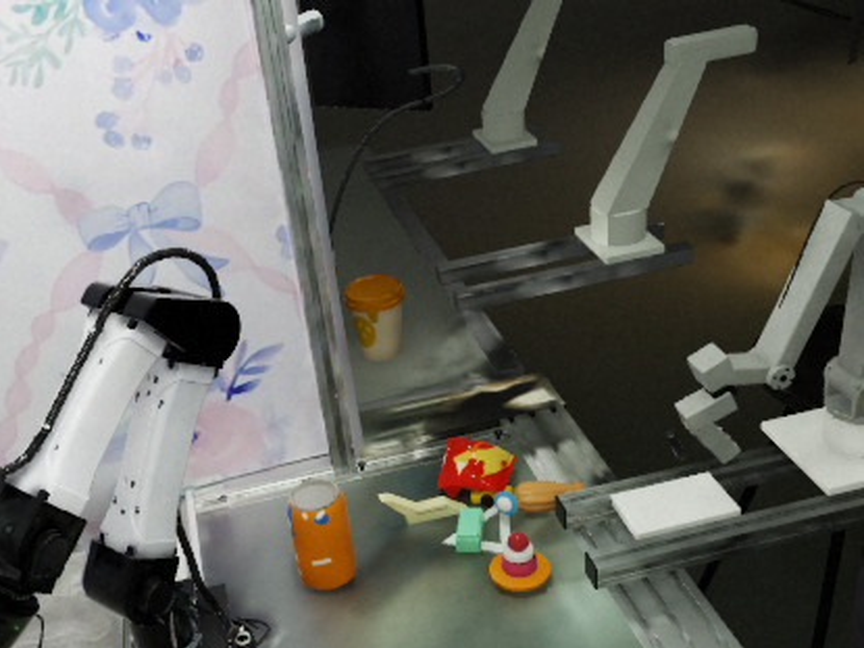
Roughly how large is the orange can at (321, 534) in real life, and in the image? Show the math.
Real size ≈ 12.2 cm
Edge pixels: (310, 479), (332, 587)
Size in pixels = √((332 − 310)² + (587 − 479)²) = 110 px
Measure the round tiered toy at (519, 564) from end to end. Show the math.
Real size ≈ 5.5 cm
Edge pixels: (501, 552), (545, 581)
Size in pixels = √((545 − 501)² + (581 − 552)²) = 53 px
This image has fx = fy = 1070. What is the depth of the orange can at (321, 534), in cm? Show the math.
Depth = focal length × real size ÷ size in pixels = 1070 × 12.2 ÷ 110 = 118.7 cm
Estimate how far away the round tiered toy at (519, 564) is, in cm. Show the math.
Depth = focal length × real size ÷ size in pixels = 1070 × 5.5 ÷ 53 = 111.0 cm
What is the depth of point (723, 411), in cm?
112.3
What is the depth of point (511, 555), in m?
1.146
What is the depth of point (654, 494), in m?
1.215
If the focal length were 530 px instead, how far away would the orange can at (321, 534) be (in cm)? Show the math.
Depth = focal length × real size ÷ size in pixels = 530 × 12.2 ÷ 110 = 58.8 cm
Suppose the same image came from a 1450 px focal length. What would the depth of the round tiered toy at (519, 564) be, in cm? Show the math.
Depth = focal length × real size ÷ size in pixels = 1450 × 5.5 ÷ 53 = 150.5 cm
